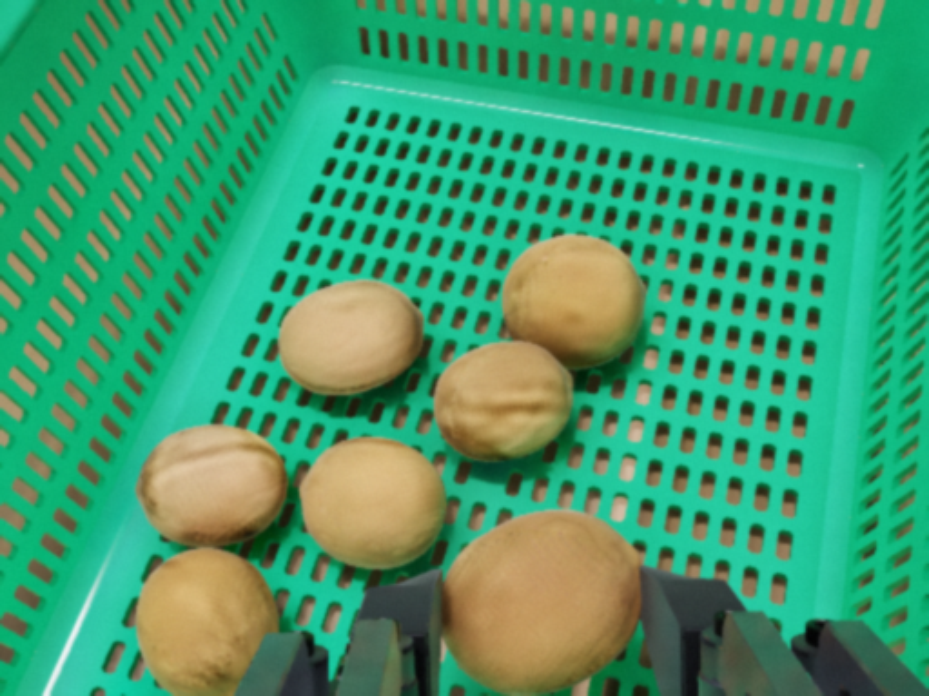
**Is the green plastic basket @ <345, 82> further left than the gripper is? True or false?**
True.

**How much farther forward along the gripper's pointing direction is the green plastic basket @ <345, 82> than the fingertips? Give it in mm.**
Approximately 149 millimeters.

